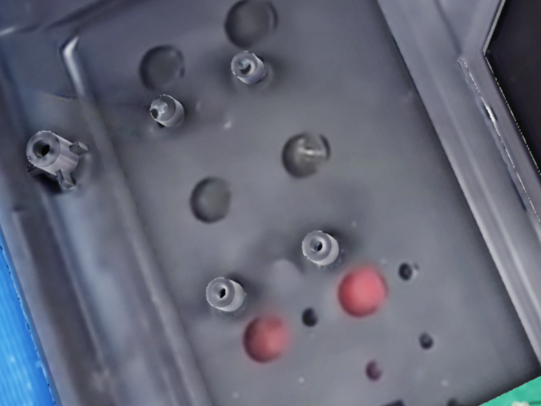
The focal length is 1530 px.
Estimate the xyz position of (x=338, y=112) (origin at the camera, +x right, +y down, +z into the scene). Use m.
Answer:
(0.014, -0.019, 0.324)

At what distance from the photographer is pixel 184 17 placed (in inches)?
13.33

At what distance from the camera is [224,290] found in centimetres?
32.0

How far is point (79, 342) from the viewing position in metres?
0.323

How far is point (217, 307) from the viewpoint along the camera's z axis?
1.039 feet

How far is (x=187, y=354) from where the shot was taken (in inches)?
12.68

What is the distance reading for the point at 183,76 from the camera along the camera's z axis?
1.102 feet

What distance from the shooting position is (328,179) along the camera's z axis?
321 mm

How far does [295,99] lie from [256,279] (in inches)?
1.55

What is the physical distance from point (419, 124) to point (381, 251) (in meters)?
0.028

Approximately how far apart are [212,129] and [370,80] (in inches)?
1.43

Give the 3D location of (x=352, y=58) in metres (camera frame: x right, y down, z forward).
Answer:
(0.018, -0.031, 0.325)

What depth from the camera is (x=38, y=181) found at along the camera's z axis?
33.6 cm

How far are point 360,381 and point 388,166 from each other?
4.5 centimetres

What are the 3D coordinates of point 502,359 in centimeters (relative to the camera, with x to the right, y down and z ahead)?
(4.6, 3.1, 30.3)

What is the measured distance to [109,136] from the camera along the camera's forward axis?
33.8cm

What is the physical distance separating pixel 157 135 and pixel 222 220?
0.025 metres

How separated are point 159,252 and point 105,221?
0.044 feet
